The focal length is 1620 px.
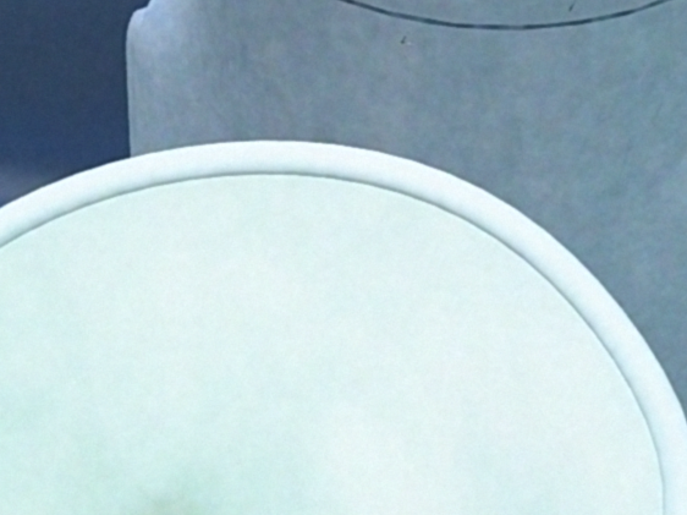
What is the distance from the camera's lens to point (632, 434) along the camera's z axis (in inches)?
5.43

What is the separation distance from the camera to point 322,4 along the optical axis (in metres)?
0.272

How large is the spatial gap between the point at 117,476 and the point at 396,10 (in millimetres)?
115

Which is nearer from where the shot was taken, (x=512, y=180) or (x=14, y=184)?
(x=512, y=180)

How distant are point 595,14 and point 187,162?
0.426ft

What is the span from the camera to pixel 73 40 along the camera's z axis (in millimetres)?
575

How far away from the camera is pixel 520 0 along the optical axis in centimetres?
26.1

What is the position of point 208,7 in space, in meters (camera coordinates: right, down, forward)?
(-0.025, -0.046, 0.307)

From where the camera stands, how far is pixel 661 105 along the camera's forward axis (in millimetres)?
289

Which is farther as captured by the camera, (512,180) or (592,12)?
(512,180)

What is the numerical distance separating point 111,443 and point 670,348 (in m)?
0.192

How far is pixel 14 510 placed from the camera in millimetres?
167

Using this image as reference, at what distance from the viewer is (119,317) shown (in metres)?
0.162

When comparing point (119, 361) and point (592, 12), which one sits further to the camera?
point (592, 12)

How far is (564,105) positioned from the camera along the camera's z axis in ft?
0.916

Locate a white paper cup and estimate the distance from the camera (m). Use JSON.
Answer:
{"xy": [252, 370], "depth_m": 0.172}

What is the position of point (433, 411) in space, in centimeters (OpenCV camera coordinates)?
(0.9, 1.6, 16.8)

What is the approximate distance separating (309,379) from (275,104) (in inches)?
5.24
